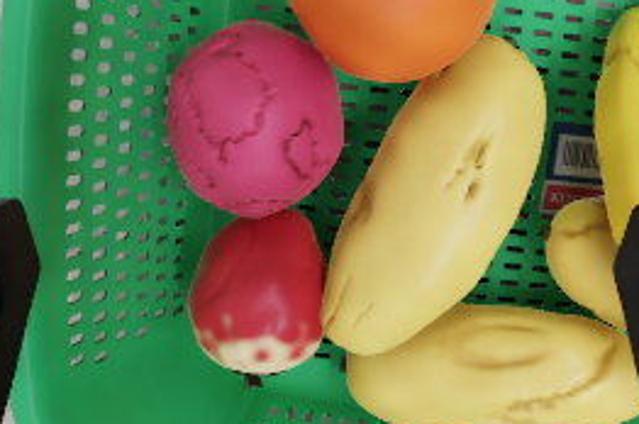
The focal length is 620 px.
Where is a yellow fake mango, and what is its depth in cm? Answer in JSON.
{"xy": [391, 242], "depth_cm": 19.3}
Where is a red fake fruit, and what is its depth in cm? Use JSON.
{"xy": [262, 315], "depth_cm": 19.9}
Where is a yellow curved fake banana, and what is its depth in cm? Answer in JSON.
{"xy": [630, 171], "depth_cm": 17.0}
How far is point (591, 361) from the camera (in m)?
0.193
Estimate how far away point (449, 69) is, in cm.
19.8
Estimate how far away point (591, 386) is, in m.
0.190
